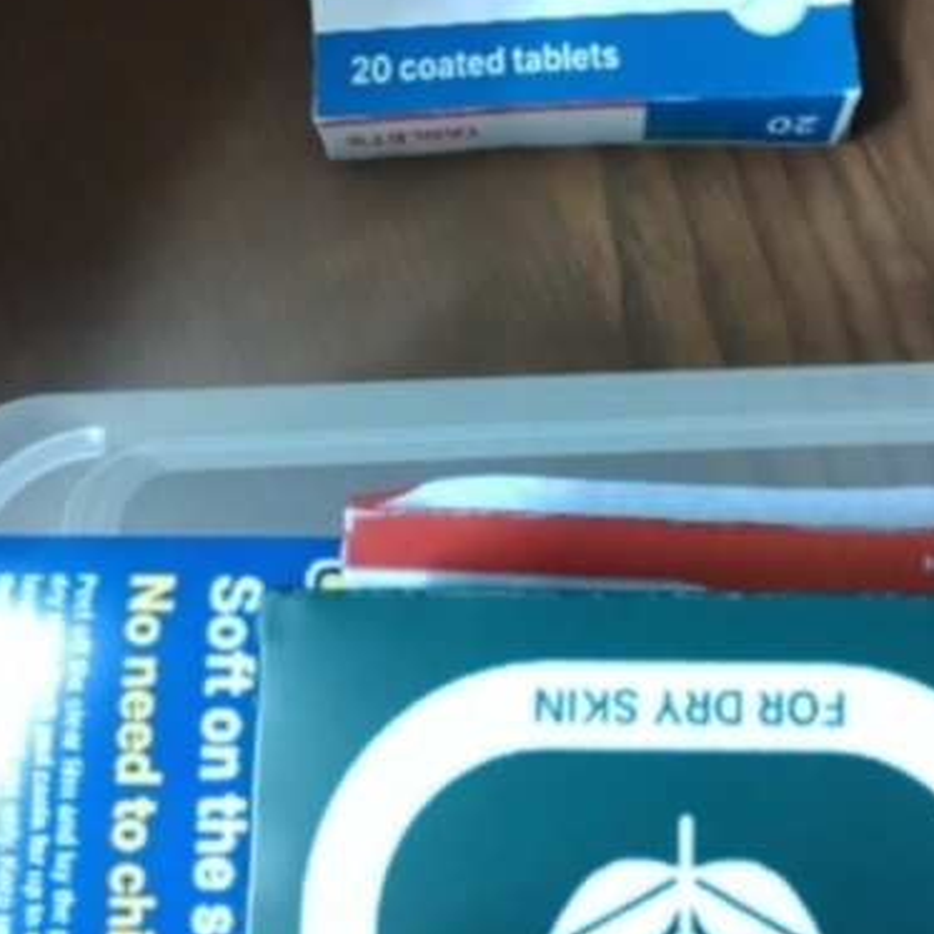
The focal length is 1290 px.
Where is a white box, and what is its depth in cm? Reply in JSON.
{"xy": [719, 16], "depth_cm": 27.5}
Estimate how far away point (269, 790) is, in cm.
8.8
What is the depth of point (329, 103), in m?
0.274
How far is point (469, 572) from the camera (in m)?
0.124
